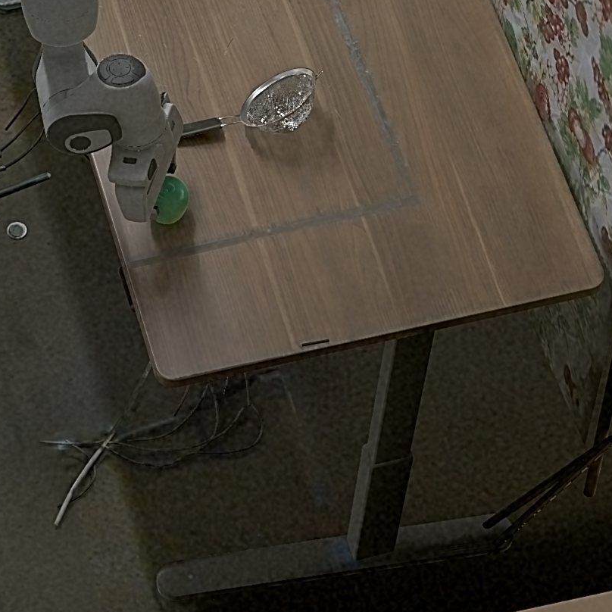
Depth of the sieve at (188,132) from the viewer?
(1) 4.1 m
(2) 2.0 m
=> (1) 4.1 m
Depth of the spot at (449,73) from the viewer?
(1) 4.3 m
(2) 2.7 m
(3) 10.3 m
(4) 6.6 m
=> (1) 4.3 m
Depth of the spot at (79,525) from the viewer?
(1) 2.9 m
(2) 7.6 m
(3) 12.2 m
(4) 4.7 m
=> (4) 4.7 m
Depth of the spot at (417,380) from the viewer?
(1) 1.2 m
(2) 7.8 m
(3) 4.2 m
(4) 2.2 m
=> (3) 4.2 m
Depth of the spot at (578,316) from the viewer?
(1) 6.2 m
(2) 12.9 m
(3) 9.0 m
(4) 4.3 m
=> (4) 4.3 m
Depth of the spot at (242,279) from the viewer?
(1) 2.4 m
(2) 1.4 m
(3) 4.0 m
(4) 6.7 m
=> (3) 4.0 m
